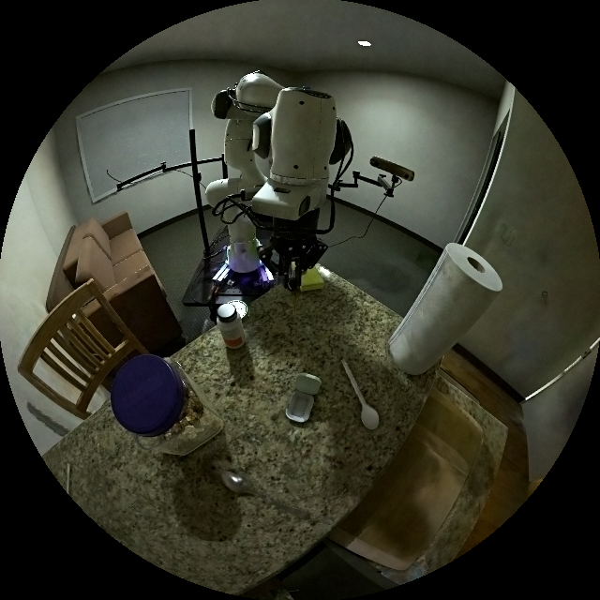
Input: how far is it the point at (305, 225) to the clear snack jar located at (184, 439)
(Unit: cm) Tell me briefly.
Output: About 37.3 cm.
Input: how far is it the wooden chair located at (83, 296) to the white plastic spoon located at (371, 416)
(Unit: cm) Tell me briefly.
Output: About 92.0 cm.
Input: how far is it the white paper towel roll located at (457, 273) to the metal spoon located at (239, 486)
(Unit: cm) Tell me briefly.
Output: About 49.2 cm.
Input: how far is it the point at (354, 472) to the white pill bottle located at (235, 339)
(Unit: cm) Tell me briefly.
Output: About 35.7 cm.
Input: how far is it the point at (149, 310) to the point at (389, 341)
(Unit: cm) Tell me briefly.
Output: About 133.4 cm.
Input: how far is it the point at (304, 167) to the point at (166, 368)
(Unit: cm) Tell me briefly.
Output: About 31.6 cm.
Input: Depth-wise, the wooden chair located at (83, 296) or the white plastic spoon located at (371, 416): which comes first? Tell me briefly.
Output: Closer: the white plastic spoon
Input: If I'm looking through this camera, how far away is the metal spoon located at (239, 486)? (Unit: cm) Tell me briefly.
Output: About 23.9 cm from the camera.
